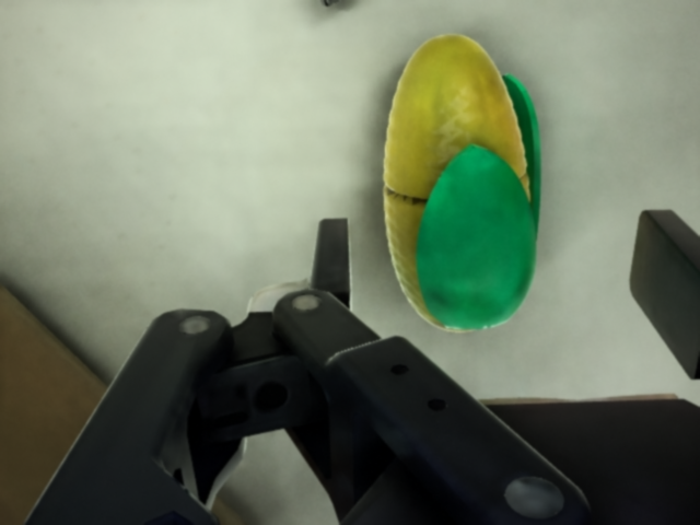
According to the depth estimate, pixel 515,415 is 10.2 centimetres from the camera.
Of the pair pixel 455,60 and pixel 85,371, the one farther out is pixel 85,371.
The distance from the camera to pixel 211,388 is 11.7 centimetres.
